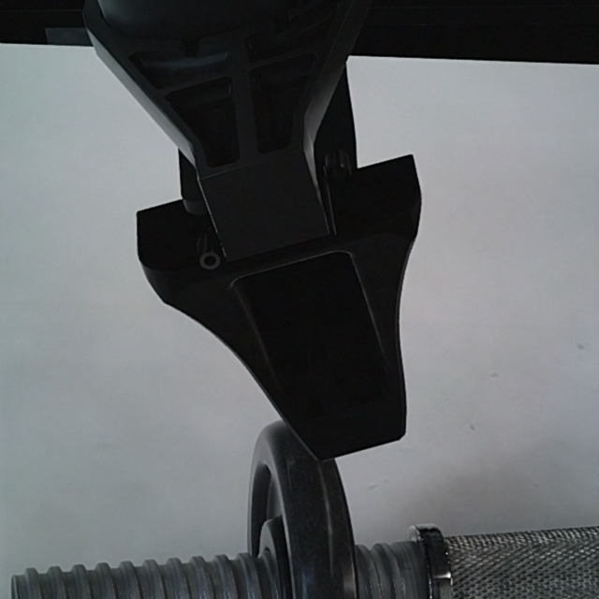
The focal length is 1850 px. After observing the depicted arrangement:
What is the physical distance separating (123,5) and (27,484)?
24.7 cm

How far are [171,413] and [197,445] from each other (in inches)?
0.64

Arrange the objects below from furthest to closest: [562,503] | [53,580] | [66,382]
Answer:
[66,382], [562,503], [53,580]

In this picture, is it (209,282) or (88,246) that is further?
(88,246)

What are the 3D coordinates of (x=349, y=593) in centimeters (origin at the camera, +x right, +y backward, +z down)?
(1.2, -45.8, 7.3)

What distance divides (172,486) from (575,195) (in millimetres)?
188

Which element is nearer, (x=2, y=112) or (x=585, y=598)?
(x=585, y=598)

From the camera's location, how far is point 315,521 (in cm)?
46.2

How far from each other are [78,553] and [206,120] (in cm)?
24.7

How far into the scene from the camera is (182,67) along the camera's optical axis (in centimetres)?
37.5

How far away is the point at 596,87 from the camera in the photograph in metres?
0.706

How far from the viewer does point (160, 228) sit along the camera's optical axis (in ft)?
1.190

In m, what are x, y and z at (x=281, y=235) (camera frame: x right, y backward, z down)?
(-0.003, -0.340, -0.012)

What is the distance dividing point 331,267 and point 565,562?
0.540 feet

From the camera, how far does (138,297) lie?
64.3cm

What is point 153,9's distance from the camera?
0.376m

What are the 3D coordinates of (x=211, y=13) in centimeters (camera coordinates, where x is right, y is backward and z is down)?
(-1.8, -37.3, -5.8)

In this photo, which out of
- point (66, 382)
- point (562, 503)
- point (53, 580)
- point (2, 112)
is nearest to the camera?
point (53, 580)

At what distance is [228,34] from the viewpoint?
1.226ft

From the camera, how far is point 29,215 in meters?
0.672

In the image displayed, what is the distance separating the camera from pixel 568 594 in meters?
0.503

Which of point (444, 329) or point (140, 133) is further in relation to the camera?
point (140, 133)

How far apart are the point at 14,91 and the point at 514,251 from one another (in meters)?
0.208
